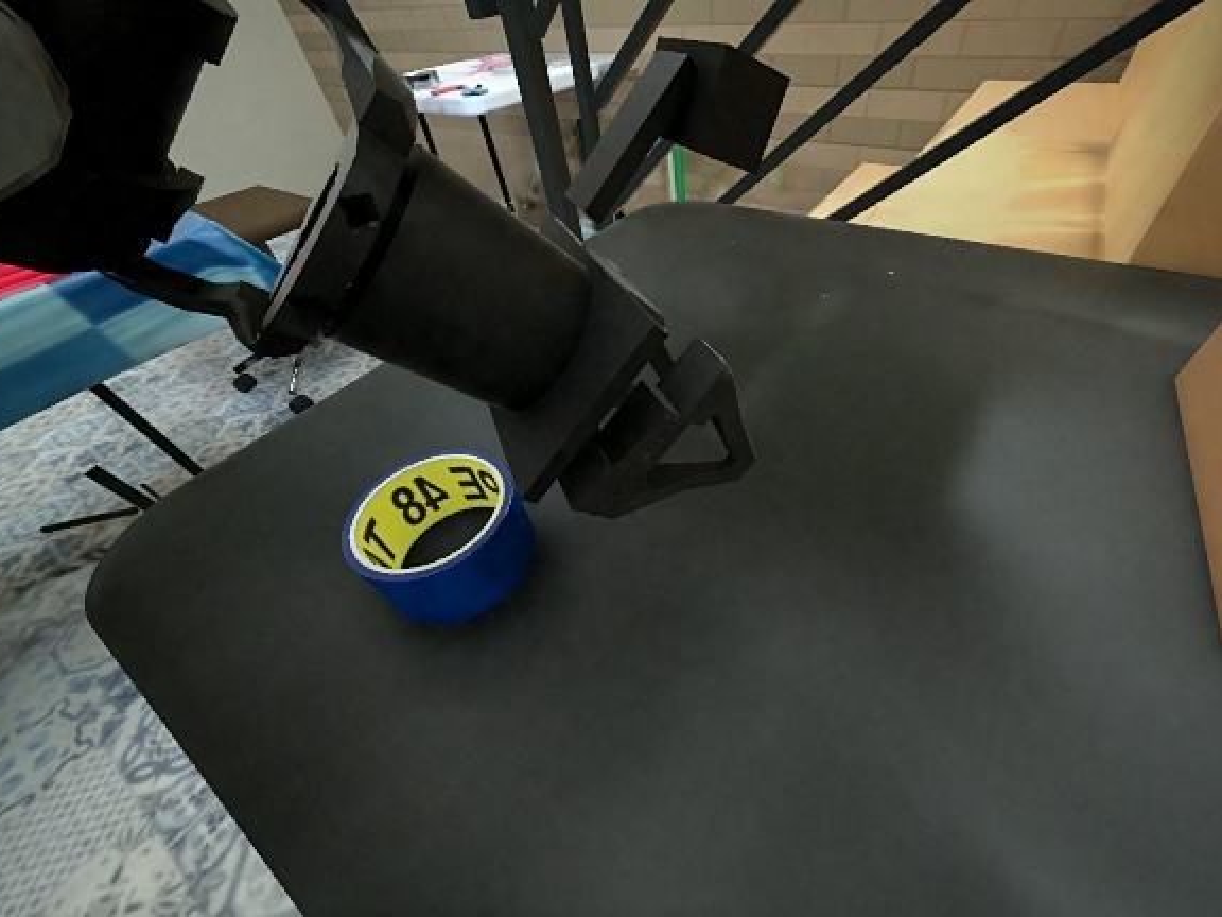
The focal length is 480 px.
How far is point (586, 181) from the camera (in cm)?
14.4
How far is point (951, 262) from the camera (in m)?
0.52
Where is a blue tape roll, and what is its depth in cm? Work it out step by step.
Location: (382, 529)
Edges: (401, 464), (476, 615)
Size in the image = √((476 - 401)² + (615 - 464)²) = 169 px
Actual size ≈ 10.0 cm
Distance from the camera = focal length · actual size / size in the image = 480 · 10.0 / 169 = 28.4 cm
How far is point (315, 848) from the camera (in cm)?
20.2
